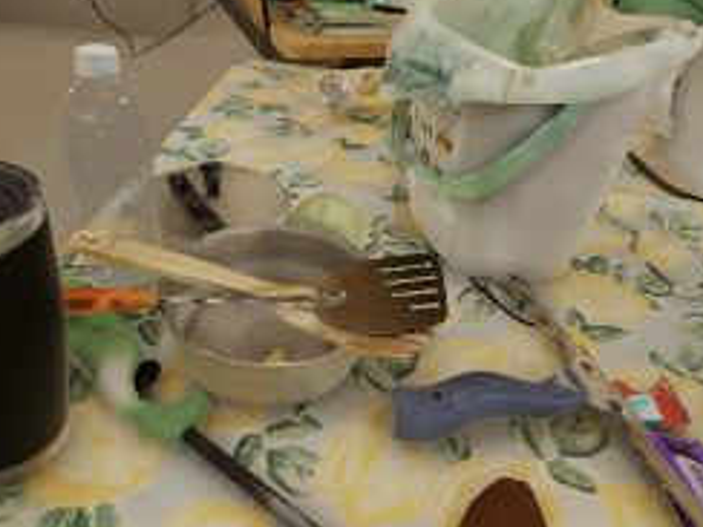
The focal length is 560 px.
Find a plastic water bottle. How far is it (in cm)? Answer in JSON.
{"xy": [116, 188], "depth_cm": 41.0}
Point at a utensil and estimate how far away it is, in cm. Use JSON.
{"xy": [574, 387], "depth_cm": 36.8}
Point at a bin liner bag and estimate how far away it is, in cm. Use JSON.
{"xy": [430, 56], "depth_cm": 44.6}
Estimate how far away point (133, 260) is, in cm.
39.4
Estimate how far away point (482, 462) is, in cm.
35.3
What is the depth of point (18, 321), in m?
0.26
